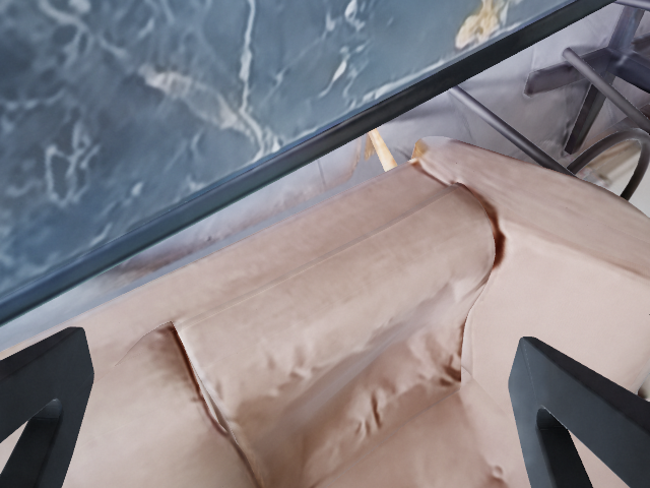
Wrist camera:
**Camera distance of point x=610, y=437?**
81 mm

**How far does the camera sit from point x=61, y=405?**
102 mm

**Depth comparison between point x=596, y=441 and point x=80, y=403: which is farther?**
Point x=80, y=403

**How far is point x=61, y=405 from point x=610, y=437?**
94 mm

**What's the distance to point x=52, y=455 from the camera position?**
99 mm

